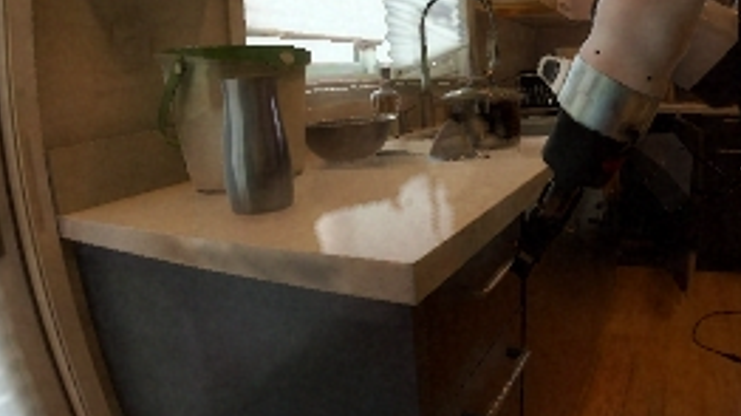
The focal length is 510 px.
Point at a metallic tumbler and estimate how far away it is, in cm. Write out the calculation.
Pixel: (264, 165)
Endpoints: (253, 76), (260, 214)
Size in the image = sqrt((260 - 253)^2 + (214 - 76)^2) = 138 px
True size ≈ 15.9 cm
Depth = focal length * true size / size in the image = 510 * 15.9 / 138 = 58.8 cm
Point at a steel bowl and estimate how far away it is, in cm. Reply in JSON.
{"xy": [357, 131], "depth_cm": 92.3}
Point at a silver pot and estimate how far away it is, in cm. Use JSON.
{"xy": [496, 128], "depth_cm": 97.2}
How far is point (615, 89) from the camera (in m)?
0.39
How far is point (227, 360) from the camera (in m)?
0.57
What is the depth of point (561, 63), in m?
0.45
